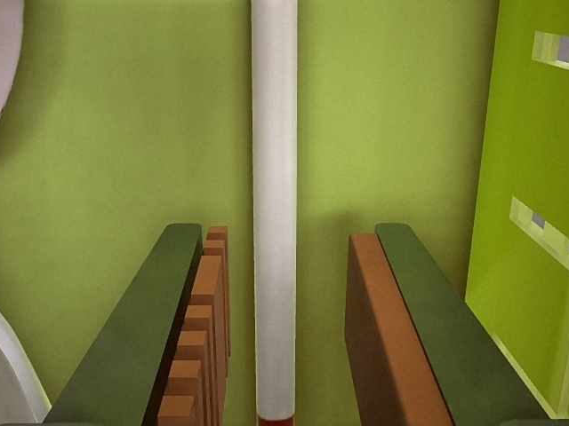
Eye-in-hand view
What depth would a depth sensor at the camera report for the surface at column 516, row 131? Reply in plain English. It's 74 mm away.
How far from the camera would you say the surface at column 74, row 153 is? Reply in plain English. I'd estimate 84 mm.
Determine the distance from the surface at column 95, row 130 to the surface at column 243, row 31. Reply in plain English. Somewhere around 24 mm.
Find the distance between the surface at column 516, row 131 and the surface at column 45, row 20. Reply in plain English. Close to 61 mm.
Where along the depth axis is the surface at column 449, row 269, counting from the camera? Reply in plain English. Looks like 92 mm.
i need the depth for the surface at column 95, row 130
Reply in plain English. Approximately 83 mm.
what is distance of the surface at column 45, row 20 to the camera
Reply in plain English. That's 78 mm.
